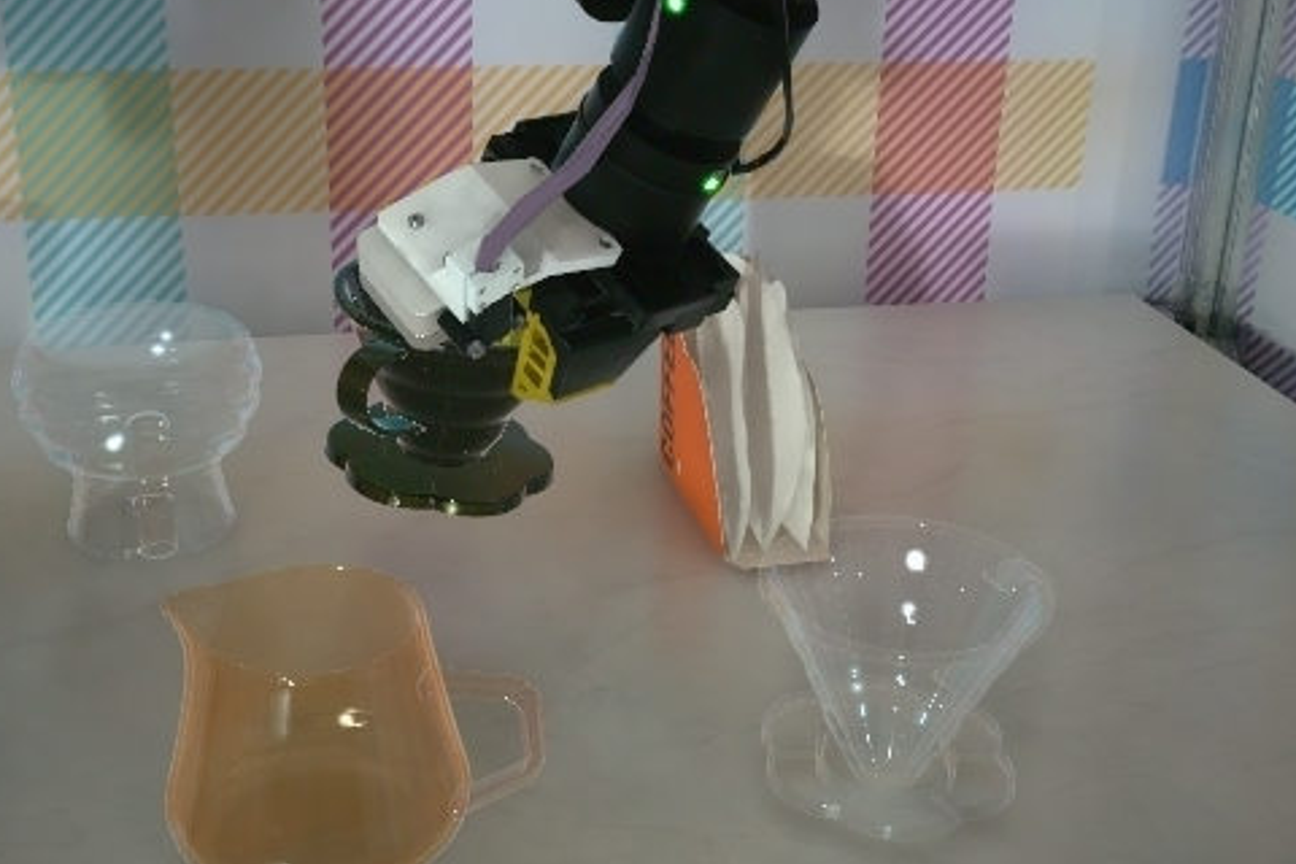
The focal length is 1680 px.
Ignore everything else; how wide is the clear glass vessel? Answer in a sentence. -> It's about 0.094m across.
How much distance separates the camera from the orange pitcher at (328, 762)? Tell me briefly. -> 0.532m from the camera.
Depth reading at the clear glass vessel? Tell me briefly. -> Around 0.722m.
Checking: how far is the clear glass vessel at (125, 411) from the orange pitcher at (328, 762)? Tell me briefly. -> About 0.253m, straight-line.
